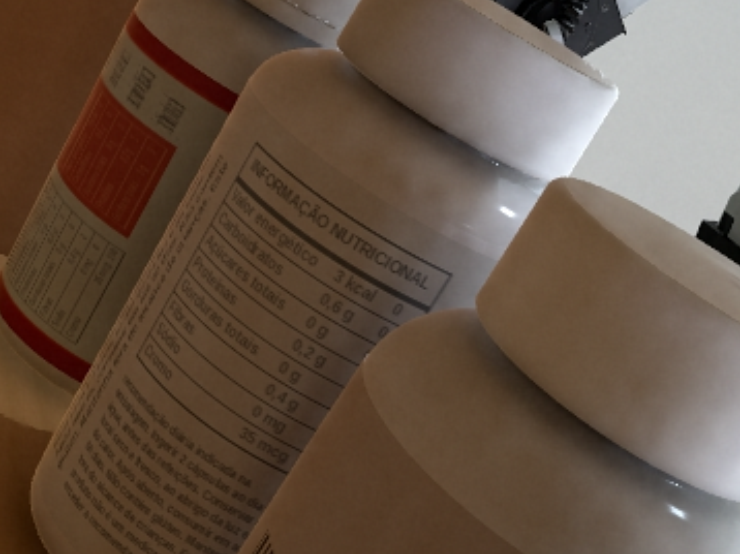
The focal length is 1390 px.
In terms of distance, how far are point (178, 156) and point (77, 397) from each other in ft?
0.213

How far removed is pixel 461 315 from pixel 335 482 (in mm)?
31

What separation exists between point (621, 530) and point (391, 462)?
0.030 metres

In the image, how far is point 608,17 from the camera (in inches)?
25.32

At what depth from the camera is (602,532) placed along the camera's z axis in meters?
0.168

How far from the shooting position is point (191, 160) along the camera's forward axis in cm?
31.2

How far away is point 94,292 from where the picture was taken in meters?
0.322

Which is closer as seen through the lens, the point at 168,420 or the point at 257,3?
the point at 168,420

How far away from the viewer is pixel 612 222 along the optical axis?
182 millimetres

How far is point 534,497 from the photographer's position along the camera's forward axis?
6.65 inches

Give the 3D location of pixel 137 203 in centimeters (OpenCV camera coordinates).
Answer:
(-5.3, -1.7, 31.6)

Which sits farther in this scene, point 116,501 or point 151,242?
point 151,242

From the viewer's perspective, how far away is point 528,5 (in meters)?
0.614

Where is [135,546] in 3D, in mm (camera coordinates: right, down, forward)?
(-43, 50, 255)

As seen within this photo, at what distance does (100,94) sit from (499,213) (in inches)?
4.96

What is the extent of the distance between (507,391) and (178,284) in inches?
3.62

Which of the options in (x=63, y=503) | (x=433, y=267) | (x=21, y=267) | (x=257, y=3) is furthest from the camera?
(x=21, y=267)

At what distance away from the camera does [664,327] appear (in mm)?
168

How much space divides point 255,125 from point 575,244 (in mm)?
87

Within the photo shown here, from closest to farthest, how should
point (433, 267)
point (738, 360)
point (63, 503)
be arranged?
point (738, 360) < point (433, 267) < point (63, 503)

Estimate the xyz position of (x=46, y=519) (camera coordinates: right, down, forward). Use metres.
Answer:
(-0.063, 0.047, 0.268)

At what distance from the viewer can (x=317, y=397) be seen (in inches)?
9.56

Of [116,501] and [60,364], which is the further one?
[60,364]
